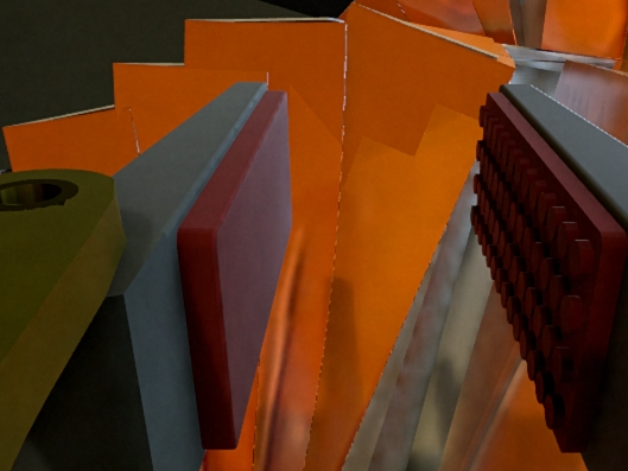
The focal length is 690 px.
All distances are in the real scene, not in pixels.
Euclidean the point at (603, 49)–the point at (531, 11) = 0.12 m
farther of the point at (235, 36) and the point at (531, 11) = the point at (531, 11)
greater camera distance (the point at (200, 27), the point at (603, 49)) = the point at (603, 49)
the point at (527, 224) vs the point at (48, 157) farther = the point at (48, 157)
lens-to-point at (296, 304) distance = 0.22 m
Distance (the point at (527, 224), the point at (200, 27)) = 0.16 m
